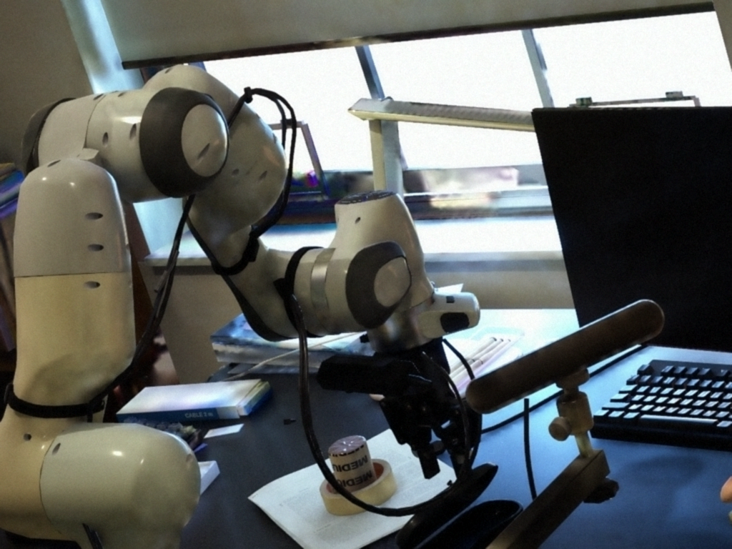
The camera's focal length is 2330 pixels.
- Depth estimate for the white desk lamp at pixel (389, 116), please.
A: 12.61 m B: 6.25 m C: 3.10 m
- C
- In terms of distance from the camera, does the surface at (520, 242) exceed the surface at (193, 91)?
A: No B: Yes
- B
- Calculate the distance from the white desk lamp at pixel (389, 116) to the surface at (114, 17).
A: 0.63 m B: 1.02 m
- B
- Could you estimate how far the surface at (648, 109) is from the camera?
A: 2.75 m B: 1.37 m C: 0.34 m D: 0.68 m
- A
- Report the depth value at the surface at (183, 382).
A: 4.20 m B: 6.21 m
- A
